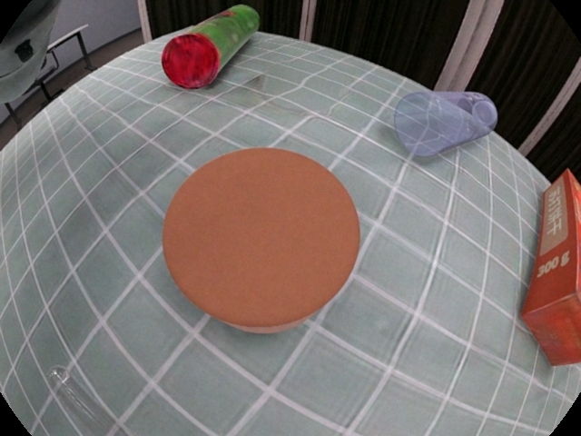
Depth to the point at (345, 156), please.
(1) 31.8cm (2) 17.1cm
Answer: (2) 17.1cm
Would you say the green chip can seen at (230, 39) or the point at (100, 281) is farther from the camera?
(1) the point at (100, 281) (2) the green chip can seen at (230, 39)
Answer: (2) the green chip can seen at (230, 39)
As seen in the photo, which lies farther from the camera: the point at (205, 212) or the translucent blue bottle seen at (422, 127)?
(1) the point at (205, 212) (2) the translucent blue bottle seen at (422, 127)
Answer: (2) the translucent blue bottle seen at (422, 127)
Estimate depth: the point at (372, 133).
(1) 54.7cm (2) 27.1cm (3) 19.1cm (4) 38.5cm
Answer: (3) 19.1cm
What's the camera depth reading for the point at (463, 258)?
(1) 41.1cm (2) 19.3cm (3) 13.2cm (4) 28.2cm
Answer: (3) 13.2cm
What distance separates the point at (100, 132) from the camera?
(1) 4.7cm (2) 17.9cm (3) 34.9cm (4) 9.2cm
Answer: (2) 17.9cm
